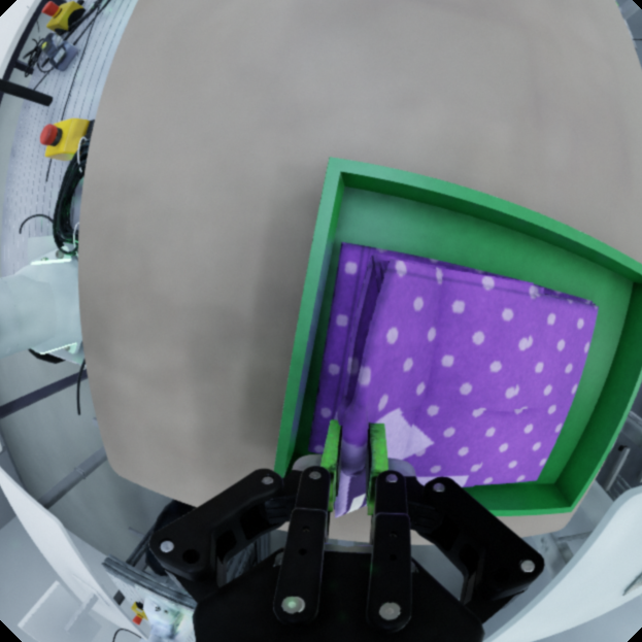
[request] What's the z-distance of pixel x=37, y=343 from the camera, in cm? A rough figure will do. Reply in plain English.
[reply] Pixel x=37, y=343 is at a depth of 31 centimetres.
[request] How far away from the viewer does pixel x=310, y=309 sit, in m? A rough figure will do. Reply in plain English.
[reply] From the lens, pixel x=310, y=309 is about 0.18 metres away.
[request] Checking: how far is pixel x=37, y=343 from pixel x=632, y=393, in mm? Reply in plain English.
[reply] Straight-line distance, pixel x=37, y=343 to pixel x=632, y=393: 693 millimetres.
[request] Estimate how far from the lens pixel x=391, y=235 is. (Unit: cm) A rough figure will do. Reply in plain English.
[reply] The z-distance from the camera to pixel x=391, y=235 is 20 centimetres.
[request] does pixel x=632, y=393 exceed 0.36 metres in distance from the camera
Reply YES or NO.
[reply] NO
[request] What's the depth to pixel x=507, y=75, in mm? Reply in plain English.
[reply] The estimated depth of pixel x=507, y=75 from the camera is 158 millimetres.
